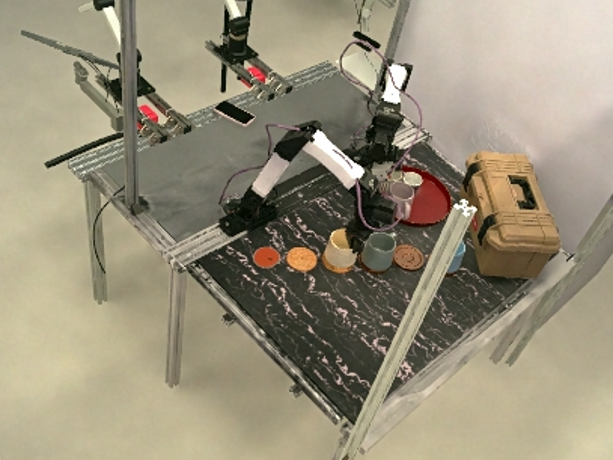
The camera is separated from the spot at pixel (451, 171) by 2.69 m.
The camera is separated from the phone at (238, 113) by 2.69 m.
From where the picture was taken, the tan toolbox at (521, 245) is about 2.19 m away.
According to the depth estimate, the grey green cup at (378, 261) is 2.22 m from the camera.
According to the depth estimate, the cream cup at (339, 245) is 2.29 m from the camera.
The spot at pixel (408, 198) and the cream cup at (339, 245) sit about 0.36 m from each other.
